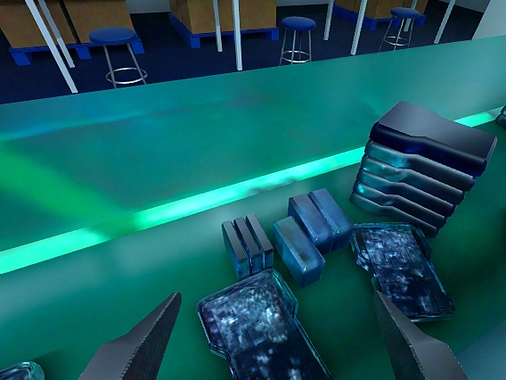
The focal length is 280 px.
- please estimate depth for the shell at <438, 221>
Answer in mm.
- Roughly 396 mm.
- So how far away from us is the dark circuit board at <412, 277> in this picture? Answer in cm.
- Roughly 35.1 cm.
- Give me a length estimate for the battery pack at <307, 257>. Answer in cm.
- Roughly 9.4 cm.
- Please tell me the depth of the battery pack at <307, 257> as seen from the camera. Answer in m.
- Roughly 0.329 m.
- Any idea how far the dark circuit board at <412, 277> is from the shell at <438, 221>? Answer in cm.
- Roughly 10.2 cm.
